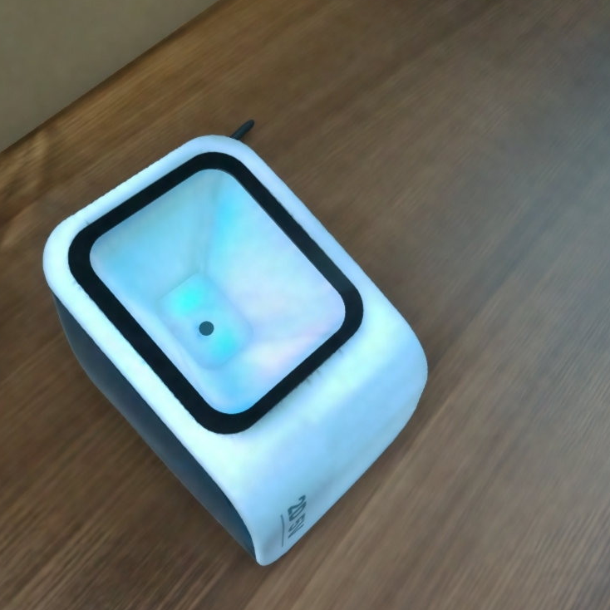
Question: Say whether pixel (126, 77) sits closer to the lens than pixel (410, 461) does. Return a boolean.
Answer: false

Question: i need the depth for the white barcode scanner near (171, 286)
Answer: It's about 10.9 inches away.

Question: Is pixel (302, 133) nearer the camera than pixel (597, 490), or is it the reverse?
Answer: The closer one is pixel (597, 490).

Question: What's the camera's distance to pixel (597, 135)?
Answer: That's 16.2 inches.

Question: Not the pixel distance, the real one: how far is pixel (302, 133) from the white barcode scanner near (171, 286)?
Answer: That's roughly 6.1 inches.

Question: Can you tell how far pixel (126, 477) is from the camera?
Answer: It's about 11.3 inches away.

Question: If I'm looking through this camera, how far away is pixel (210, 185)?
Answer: Its depth is about 10.5 inches.

